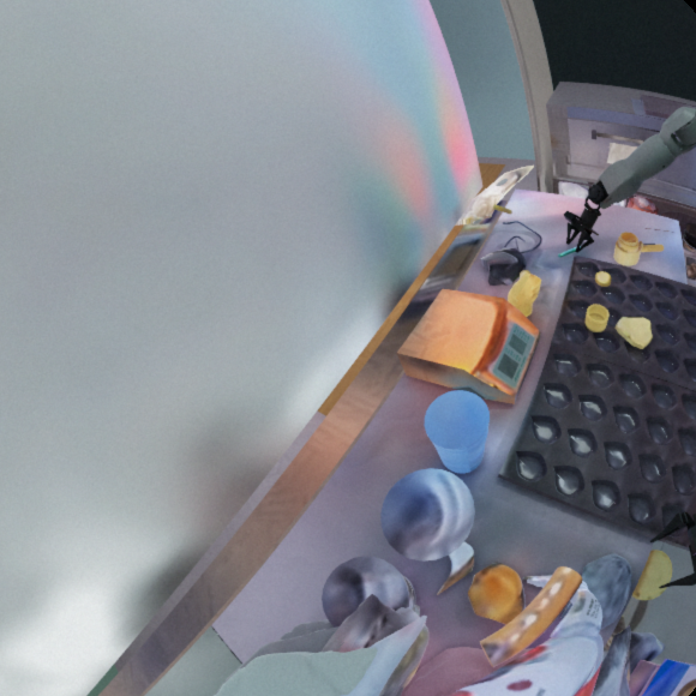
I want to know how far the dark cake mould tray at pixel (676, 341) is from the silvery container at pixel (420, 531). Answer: 88.3 centimetres
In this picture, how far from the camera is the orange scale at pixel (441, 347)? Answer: 85.6 centimetres
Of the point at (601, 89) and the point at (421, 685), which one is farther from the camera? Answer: the point at (601, 89)
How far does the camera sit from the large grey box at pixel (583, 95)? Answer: 132.1 centimetres
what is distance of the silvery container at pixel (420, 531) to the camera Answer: 56.1 centimetres
